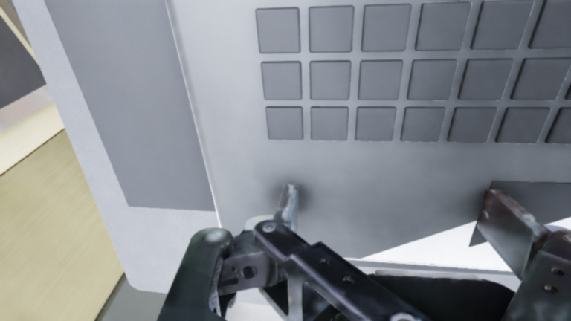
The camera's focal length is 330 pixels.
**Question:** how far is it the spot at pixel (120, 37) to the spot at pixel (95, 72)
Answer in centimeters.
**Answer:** 2.7 centimeters.

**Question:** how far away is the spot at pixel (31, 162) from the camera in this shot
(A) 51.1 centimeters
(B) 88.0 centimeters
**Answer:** B

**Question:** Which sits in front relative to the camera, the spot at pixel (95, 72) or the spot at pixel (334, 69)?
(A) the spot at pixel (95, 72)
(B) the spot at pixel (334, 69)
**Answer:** B

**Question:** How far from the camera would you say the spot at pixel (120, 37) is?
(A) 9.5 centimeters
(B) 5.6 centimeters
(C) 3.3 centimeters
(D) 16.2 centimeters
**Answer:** D

